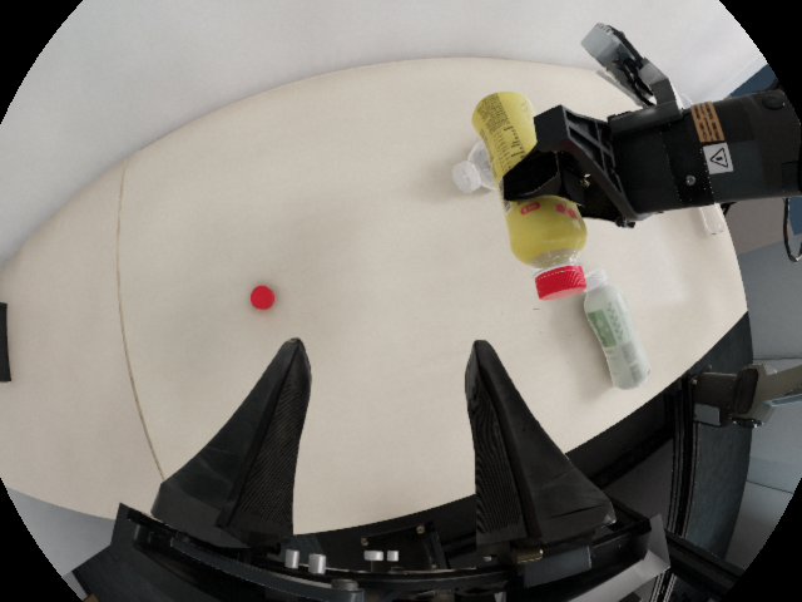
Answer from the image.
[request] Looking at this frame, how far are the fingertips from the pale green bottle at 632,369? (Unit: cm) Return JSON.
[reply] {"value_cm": 38.4}
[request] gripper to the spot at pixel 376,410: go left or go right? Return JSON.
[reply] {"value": "left"}
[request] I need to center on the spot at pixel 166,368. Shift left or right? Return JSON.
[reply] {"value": "left"}
